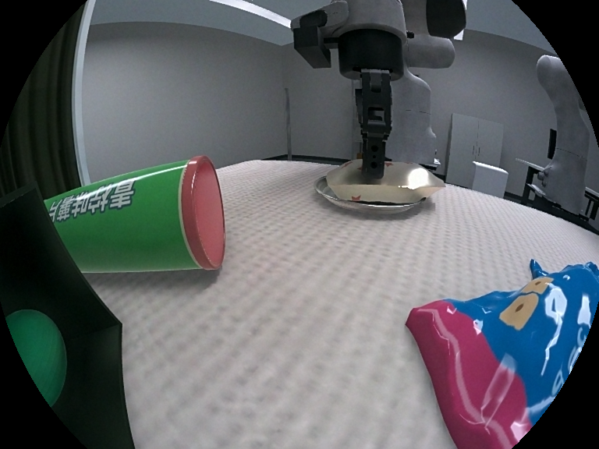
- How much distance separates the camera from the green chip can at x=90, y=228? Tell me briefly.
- Roughly 84 millimetres from the viewpoint.
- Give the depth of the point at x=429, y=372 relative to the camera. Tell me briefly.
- 62 millimetres, roughly.
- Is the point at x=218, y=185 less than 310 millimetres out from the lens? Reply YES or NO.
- YES
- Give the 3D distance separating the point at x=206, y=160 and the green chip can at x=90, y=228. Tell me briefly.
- That's roughly 88 millimetres.
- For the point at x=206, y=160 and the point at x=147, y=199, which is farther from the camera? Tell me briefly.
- I'd go with the point at x=206, y=160.
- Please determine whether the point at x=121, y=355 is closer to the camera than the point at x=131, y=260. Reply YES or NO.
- YES
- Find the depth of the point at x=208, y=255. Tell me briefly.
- Depth: 111 millimetres.
